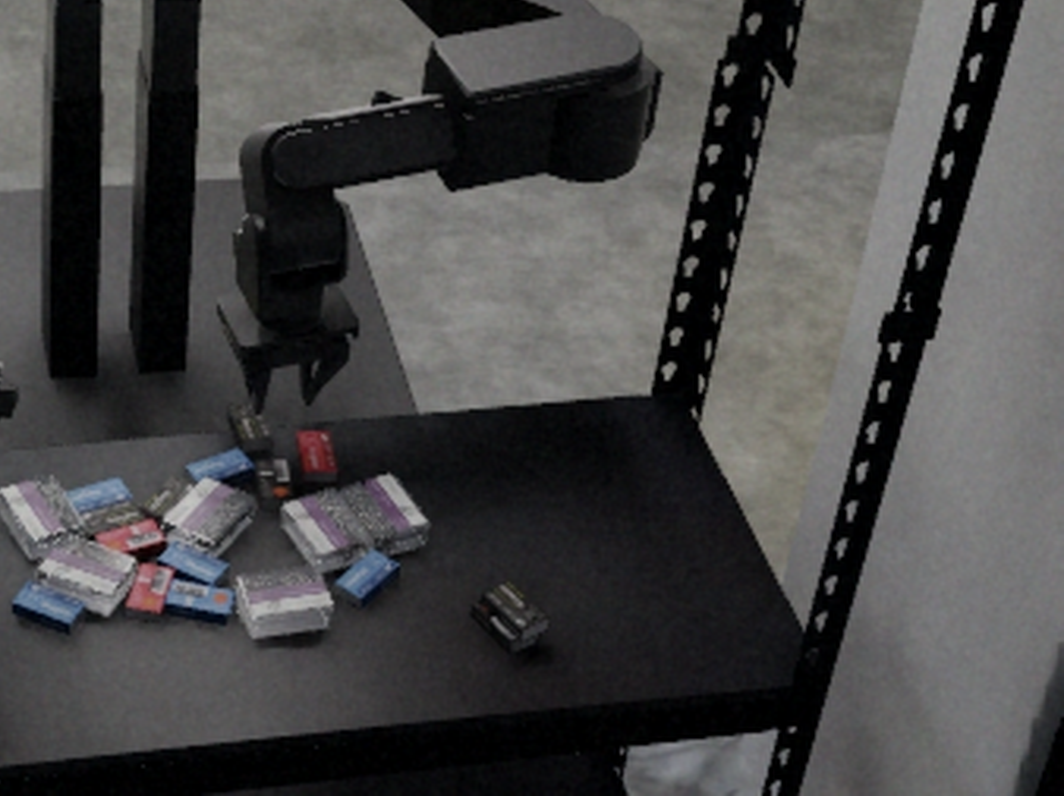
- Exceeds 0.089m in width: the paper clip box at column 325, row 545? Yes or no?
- No
